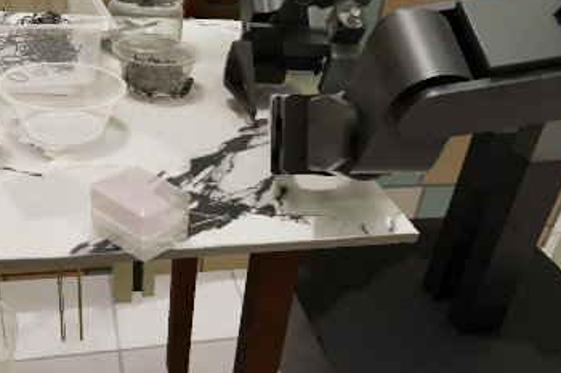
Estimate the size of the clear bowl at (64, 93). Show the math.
Physical size ≈ 9.6 cm
Edges: (8, 103), (118, 103)
Size in the image = 118 - 8 = 110 px
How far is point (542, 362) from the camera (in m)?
1.087
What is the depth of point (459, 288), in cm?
111.9
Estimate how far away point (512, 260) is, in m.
1.045
